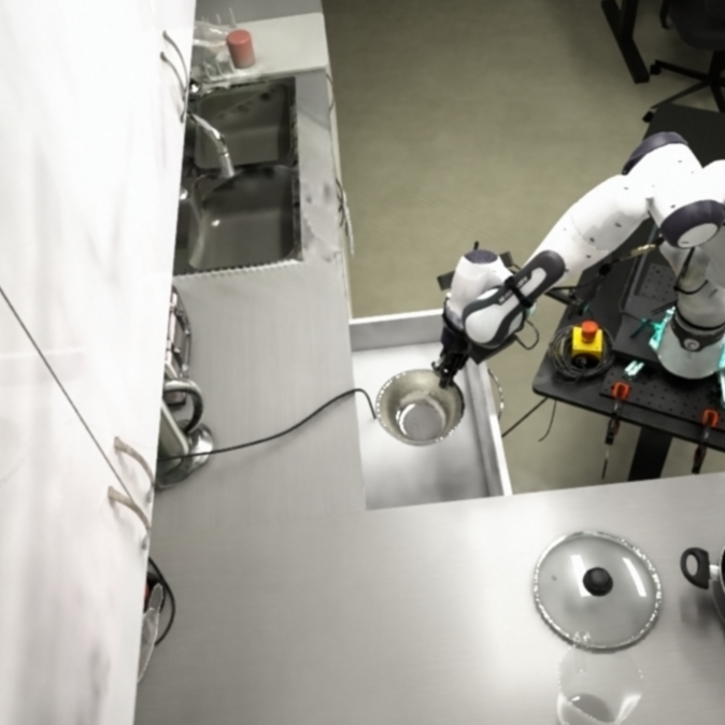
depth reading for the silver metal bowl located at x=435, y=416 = 2.0m.
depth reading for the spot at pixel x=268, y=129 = 3.1m.
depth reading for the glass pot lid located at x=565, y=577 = 1.8m.
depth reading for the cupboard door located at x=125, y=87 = 1.5m.
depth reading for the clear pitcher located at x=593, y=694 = 1.6m.
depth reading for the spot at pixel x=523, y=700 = 1.6m.
